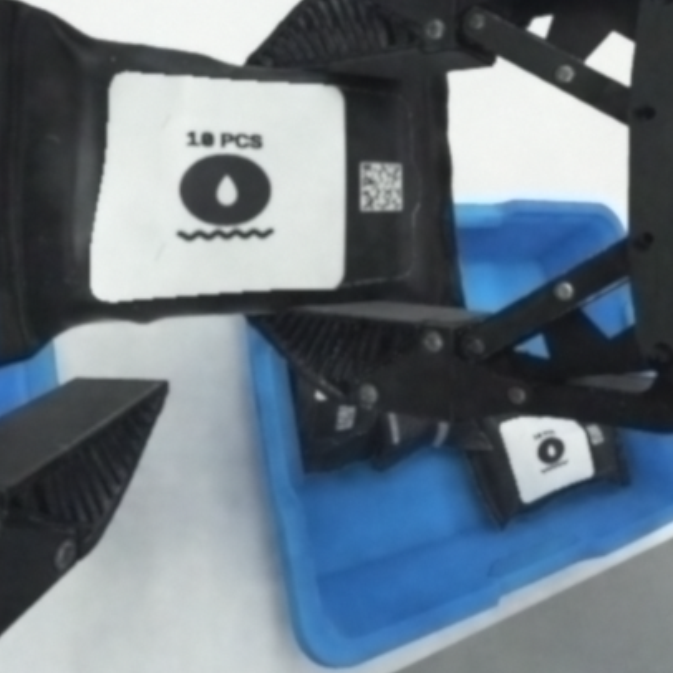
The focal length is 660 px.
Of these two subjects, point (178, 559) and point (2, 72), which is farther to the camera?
point (178, 559)

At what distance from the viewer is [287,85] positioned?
16.9cm

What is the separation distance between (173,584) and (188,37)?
343 millimetres

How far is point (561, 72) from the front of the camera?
130 millimetres

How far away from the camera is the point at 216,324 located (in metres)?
0.421

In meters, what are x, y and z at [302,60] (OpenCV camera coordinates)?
(-0.010, -0.077, 0.176)

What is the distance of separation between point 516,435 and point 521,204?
0.530 ft

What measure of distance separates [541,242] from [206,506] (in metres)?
0.313

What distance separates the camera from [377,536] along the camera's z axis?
1.447ft

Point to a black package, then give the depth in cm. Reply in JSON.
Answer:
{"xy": [111, 224], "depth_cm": 16.4}

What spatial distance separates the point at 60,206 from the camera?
0.165 meters

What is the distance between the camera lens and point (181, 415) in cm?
40.3

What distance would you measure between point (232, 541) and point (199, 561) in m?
0.020

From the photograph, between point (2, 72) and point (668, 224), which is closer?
point (668, 224)

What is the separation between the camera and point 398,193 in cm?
18.6

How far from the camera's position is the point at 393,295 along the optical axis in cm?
19.7

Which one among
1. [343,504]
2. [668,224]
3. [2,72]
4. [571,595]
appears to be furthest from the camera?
[571,595]

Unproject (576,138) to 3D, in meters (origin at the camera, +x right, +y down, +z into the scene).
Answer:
(0.240, -0.198, 0.616)
